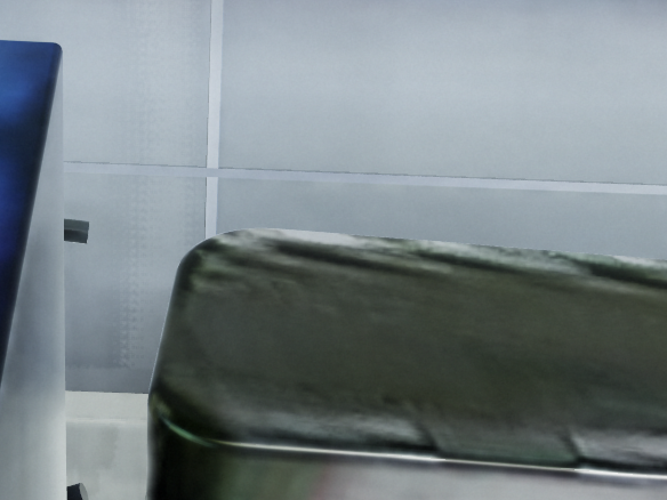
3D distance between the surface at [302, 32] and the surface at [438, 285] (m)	0.115
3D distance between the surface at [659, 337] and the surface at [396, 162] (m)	0.148
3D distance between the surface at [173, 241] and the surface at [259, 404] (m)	0.178
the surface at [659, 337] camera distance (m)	1.091
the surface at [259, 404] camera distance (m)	1.047
